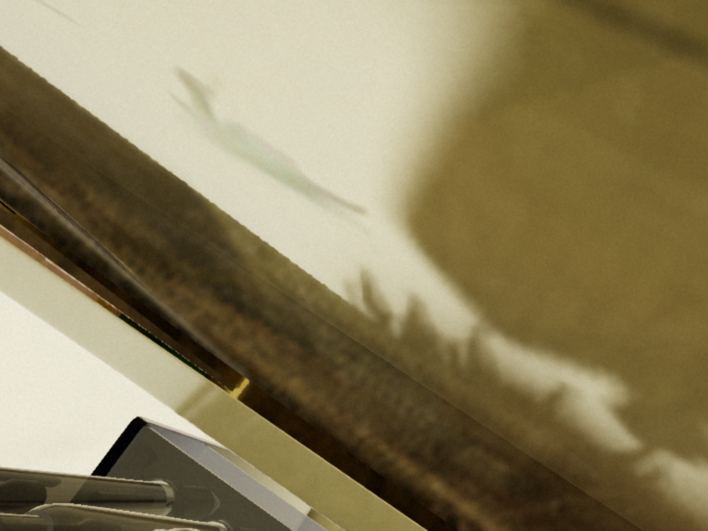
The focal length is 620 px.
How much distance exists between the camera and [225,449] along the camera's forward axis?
0.255 m

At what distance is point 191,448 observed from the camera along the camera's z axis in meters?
0.224

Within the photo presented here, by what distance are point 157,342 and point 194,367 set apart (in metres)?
0.209

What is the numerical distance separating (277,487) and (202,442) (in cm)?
14.8

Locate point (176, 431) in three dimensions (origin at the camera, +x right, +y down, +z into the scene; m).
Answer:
(-0.058, 0.054, 0.207)

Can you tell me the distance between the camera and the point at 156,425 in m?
0.192

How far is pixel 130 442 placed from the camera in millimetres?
183

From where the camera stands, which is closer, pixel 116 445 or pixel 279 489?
pixel 116 445

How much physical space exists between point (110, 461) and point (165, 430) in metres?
0.020

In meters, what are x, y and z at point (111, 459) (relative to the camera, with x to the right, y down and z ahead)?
(-0.069, 0.055, 0.182)

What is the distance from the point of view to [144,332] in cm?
117.7

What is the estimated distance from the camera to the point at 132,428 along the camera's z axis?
18.4 centimetres

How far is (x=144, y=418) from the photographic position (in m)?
0.188

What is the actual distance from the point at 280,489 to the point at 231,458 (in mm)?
115

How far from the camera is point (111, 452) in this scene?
0.599 feet

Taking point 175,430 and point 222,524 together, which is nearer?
point 222,524

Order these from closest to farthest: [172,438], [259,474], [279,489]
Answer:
[172,438]
[259,474]
[279,489]

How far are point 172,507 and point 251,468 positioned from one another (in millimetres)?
125

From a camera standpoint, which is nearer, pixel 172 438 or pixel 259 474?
pixel 172 438

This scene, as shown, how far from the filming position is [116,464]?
182mm

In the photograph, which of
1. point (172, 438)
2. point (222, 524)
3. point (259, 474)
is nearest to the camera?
point (222, 524)

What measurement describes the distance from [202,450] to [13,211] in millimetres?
1780

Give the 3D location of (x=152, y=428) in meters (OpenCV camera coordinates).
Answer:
(-0.060, 0.049, 0.190)
